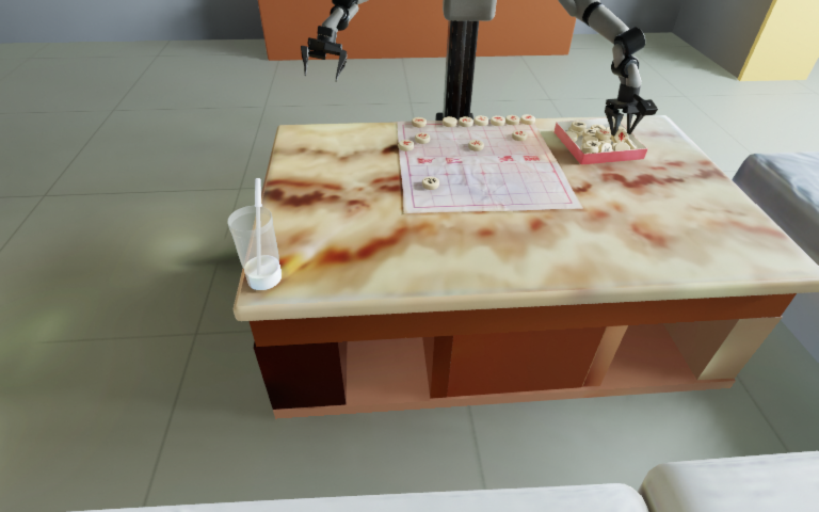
1. What distance separates the clear cup at (261, 257) from the red box at (562, 129)? (in m) Roughly is fine. Answer in a sentence.
It comes to 1.0 m.
2. Before I pick it up, is the clear cup at (261, 257) wider than 0.2 m? Yes or no?
No.
3. Between the chess board sheet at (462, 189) and the clear cup at (261, 257), which is at greater depth? Answer in a sentence.
That's the chess board sheet.
